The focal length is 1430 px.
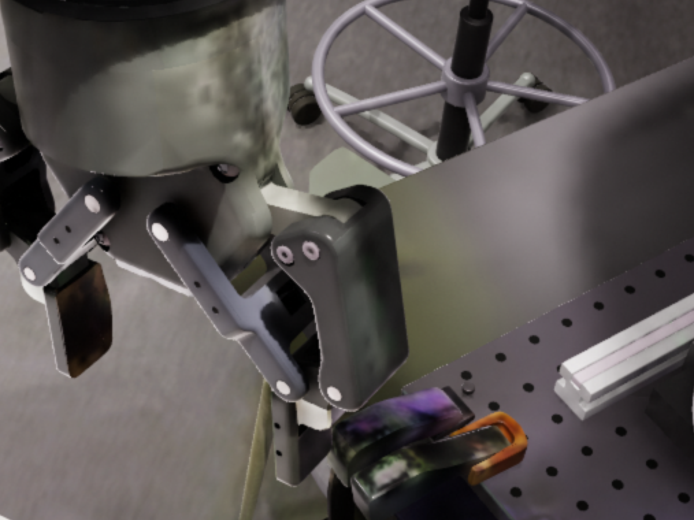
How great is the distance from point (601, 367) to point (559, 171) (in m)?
0.202

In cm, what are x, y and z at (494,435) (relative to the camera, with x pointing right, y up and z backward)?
(7.9, -9.4, -77.2)

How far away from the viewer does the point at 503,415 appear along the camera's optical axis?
2.563ft

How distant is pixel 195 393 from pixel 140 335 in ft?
0.454

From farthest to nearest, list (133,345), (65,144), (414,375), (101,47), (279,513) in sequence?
(133,345)
(279,513)
(414,375)
(65,144)
(101,47)

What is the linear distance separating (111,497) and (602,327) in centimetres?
127.9

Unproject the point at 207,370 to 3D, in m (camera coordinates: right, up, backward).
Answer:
(-0.211, -0.166, -2.163)

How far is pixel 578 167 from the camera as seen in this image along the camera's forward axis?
0.966 m

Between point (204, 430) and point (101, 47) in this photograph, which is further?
point (204, 430)

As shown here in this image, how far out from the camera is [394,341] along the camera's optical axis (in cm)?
40.1

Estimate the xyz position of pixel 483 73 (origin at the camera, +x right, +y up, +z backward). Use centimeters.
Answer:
(20.8, 28.4, -217.5)

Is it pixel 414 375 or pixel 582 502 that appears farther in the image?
pixel 414 375

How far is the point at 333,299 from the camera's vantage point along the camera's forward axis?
377mm

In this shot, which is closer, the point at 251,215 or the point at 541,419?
the point at 251,215

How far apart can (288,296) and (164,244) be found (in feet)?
0.144

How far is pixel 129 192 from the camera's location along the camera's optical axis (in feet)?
1.338

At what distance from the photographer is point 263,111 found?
0.376m

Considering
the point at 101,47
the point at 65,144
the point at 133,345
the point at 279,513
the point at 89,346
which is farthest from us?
the point at 133,345

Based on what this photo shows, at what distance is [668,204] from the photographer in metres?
0.949

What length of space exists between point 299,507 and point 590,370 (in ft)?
4.163

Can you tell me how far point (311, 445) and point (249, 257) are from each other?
0.070 m

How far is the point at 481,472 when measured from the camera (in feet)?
2.491

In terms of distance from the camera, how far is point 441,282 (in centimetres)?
88.7
